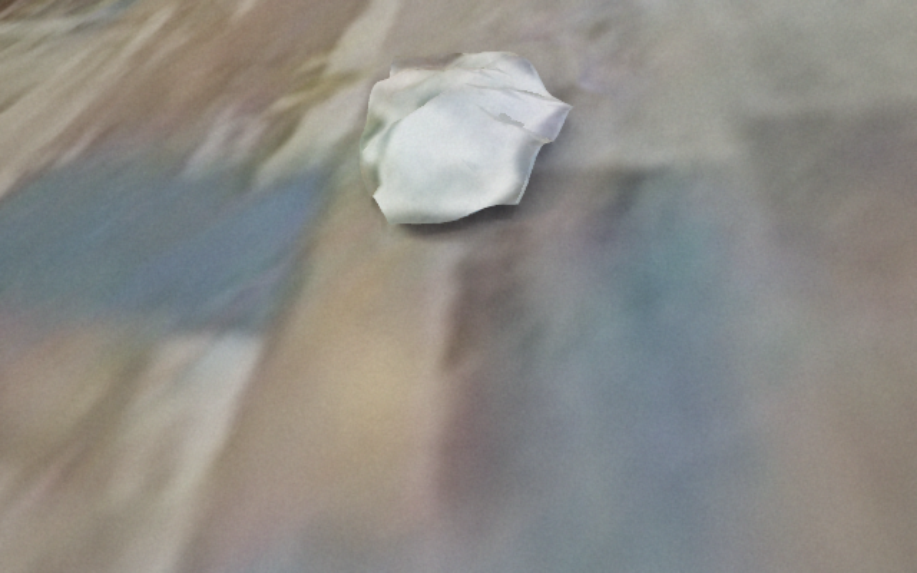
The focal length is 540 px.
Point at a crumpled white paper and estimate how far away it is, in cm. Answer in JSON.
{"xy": [430, 155], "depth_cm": 20.9}
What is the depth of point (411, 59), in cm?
27.7
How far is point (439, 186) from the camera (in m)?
0.207
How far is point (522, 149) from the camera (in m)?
0.211
